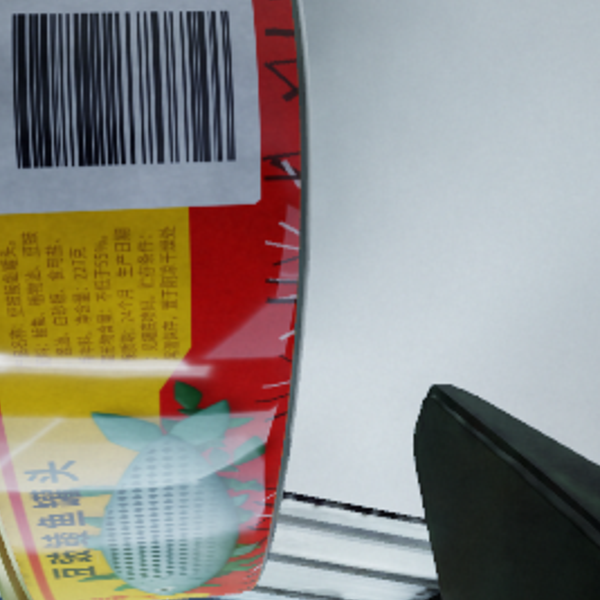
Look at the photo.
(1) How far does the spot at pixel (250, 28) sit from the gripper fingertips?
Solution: 0.048 meters
